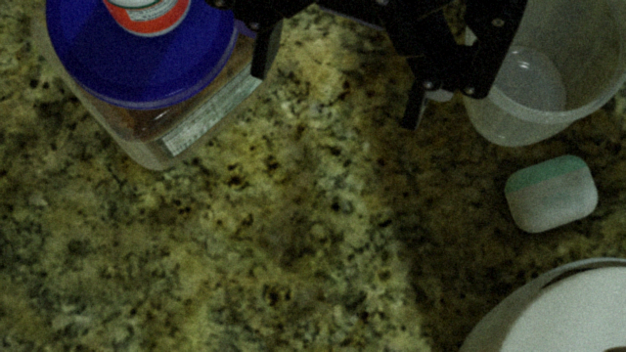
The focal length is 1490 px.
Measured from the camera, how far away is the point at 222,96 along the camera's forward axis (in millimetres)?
952

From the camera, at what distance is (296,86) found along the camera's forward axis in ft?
3.44

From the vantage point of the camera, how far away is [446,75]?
26.29 inches

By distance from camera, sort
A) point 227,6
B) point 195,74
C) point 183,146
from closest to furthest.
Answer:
point 227,6, point 195,74, point 183,146

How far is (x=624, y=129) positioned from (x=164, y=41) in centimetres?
35.0

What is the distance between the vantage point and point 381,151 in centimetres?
104.1

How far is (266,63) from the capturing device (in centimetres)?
70.3

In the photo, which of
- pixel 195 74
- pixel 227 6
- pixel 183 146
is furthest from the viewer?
pixel 183 146

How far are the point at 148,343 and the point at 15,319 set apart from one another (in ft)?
0.31

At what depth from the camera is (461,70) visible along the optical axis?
66.2cm

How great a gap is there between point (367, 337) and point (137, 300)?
161 millimetres

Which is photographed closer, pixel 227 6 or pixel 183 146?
pixel 227 6

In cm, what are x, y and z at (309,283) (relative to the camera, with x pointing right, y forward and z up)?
(-0.2, 102.9, -7.4)

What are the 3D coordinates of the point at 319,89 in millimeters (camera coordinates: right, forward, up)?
(4, 1048, 61)

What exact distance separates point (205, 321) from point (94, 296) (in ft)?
0.26

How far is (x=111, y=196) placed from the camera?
1.04 metres

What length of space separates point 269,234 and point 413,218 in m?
0.10

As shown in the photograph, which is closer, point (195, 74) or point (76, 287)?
point (195, 74)

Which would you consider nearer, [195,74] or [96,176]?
[195,74]

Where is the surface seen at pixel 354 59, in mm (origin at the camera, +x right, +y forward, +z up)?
(29, 1050, 83)

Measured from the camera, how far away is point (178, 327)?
102.6 centimetres

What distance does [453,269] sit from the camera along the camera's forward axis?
1028mm

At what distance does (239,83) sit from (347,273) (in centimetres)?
16.3
